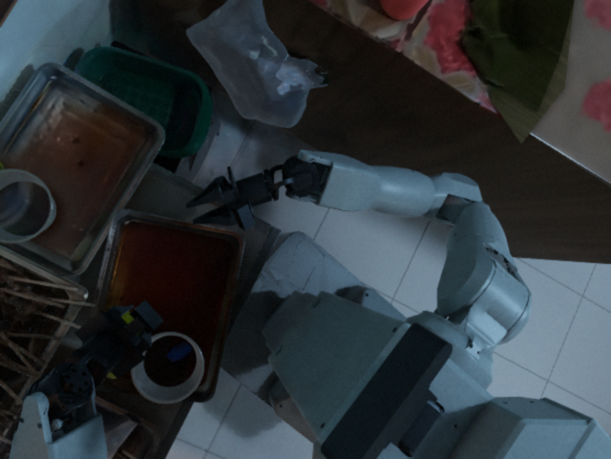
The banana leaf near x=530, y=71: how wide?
11.0 cm.
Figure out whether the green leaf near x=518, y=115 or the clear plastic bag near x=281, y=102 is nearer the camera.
The green leaf.
